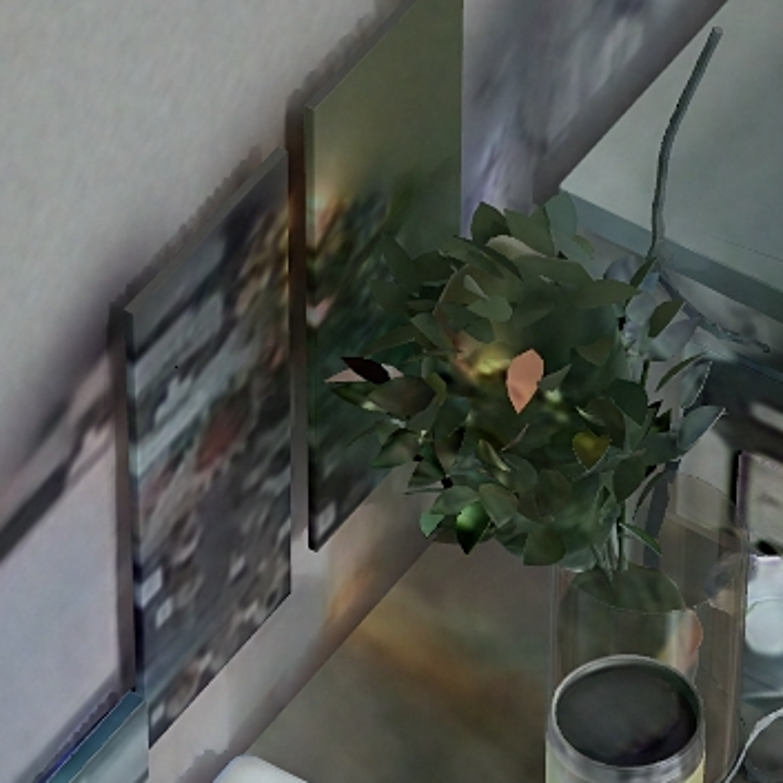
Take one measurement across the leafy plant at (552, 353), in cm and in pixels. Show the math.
True size ≈ 18.3 cm
Endpoints: (489, 538), (590, 244)
Size in pixels = √((590 - 489)² + (538 - 244)²) = 311 px
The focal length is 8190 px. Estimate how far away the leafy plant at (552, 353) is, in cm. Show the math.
Depth = focal length × true size / size in pixels = 8190 × 18.3 / 311 = 481.9 cm
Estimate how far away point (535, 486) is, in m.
4.521
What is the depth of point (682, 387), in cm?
463.1
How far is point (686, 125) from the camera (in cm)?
485.0
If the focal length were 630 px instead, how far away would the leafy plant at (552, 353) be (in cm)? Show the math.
Depth = focal length × true size / size in pixels = 630 × 18.3 / 311 = 37.1 cm
